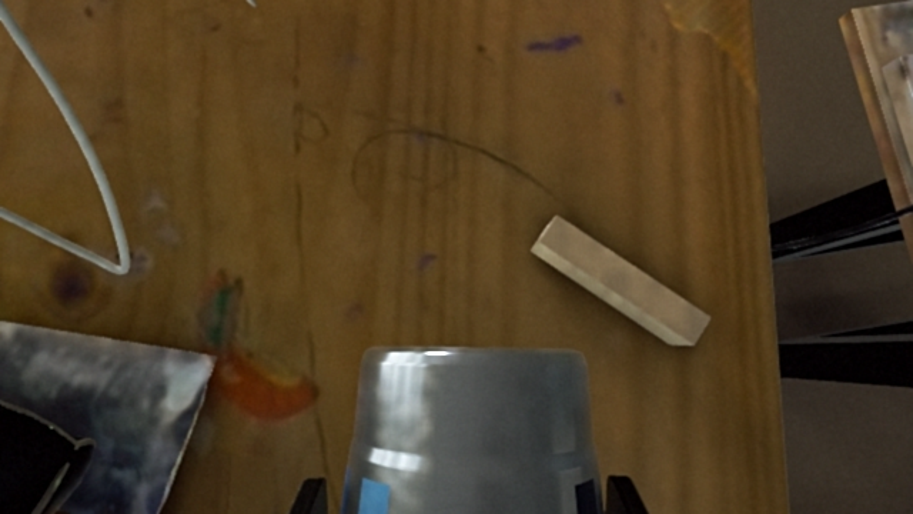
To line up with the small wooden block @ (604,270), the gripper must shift right.
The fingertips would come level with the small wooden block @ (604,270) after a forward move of 7 centimetres.
